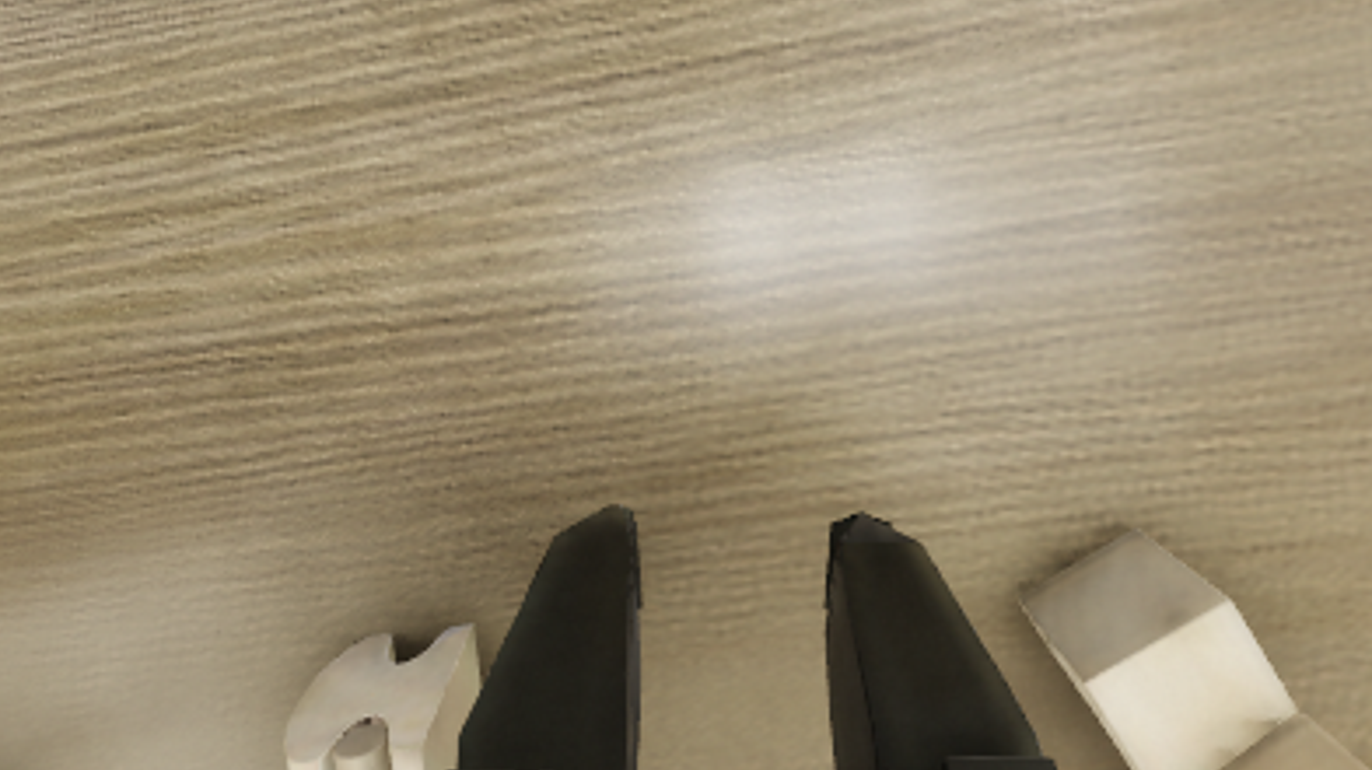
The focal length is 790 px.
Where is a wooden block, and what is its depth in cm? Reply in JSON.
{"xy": [1174, 705], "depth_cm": 14.0}
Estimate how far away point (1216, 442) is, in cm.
16.5
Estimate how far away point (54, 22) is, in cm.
15.6
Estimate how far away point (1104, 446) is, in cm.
16.5
